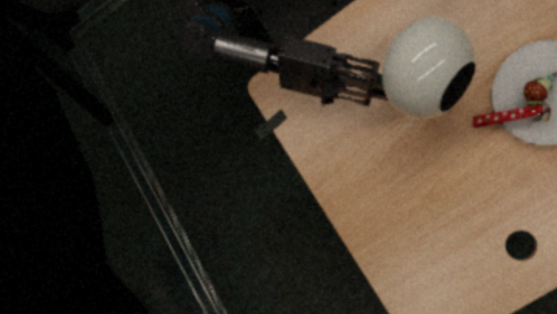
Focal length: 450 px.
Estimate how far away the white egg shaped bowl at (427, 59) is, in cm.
58.1
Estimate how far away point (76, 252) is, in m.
1.52
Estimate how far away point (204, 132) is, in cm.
156.5
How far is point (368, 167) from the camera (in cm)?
79.1
